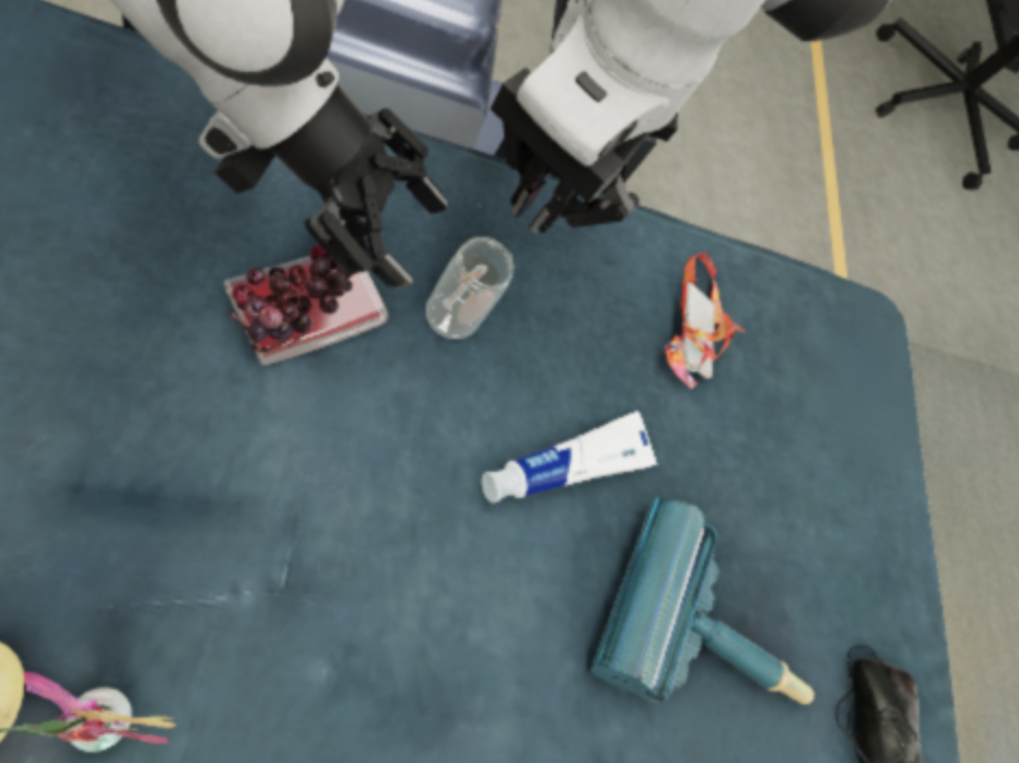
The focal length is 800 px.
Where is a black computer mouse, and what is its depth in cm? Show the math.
Location: (887, 729)
Edge pixels: (847, 736), (918, 710)
Apparent span = √((918 - 847)² + (736 - 710)²) = 76 px
Physical span ≈ 7.7 cm
Depth = focal length × physical span / apparent span = 800 × 7.7 / 76 = 81.1 cm
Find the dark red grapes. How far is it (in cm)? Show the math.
Location: (290, 307)
Edge pixels: (270, 269), (312, 324)
Apparent span = √((312 - 270)² + (324 - 269)²) = 69 px
Physical span ≈ 6.0 cm
Depth = focal length × physical span / apparent span = 800 × 6.0 / 69 = 69.6 cm
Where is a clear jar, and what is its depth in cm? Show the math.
Location: (453, 305)
Edge pixels: (444, 271), (495, 305)
Apparent span = √((495 - 444)² + (305 - 271)²) = 61 px
Physical span ≈ 5.5 cm
Depth = focal length × physical span / apparent span = 800 × 5.5 / 61 = 72.1 cm
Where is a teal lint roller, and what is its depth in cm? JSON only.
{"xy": [678, 648], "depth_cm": 72.8}
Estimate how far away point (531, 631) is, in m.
0.72
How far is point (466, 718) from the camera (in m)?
0.67
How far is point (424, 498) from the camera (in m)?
0.73
